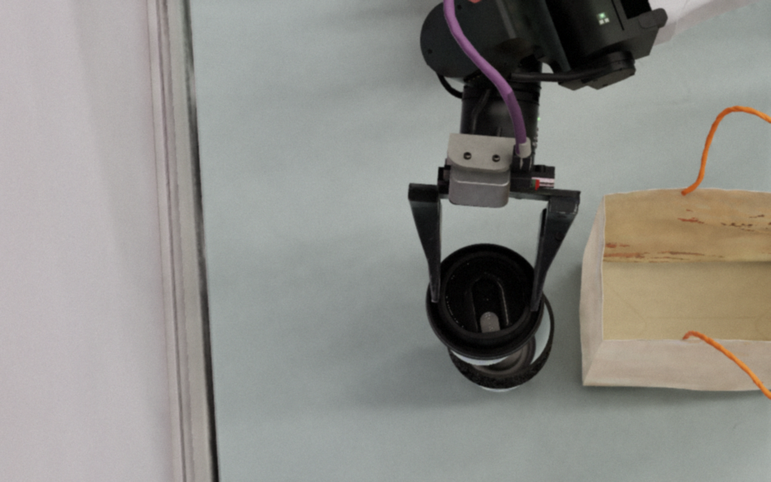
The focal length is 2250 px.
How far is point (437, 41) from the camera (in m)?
1.59
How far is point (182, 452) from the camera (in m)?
1.99
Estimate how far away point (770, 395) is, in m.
1.62
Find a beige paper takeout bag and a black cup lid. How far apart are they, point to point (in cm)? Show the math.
Beige paper takeout bag: pixel (707, 315), depth ≈ 198.1 cm
Black cup lid: pixel (506, 297), depth ≈ 170.3 cm
Difference across the image ≈ 19.3 cm
Depth difference = 198.1 − 170.3 = 27.8 cm
Total distance = √(difference across the image² + depth difference²) = √(19.3² + 27.8²) = 33.8 cm
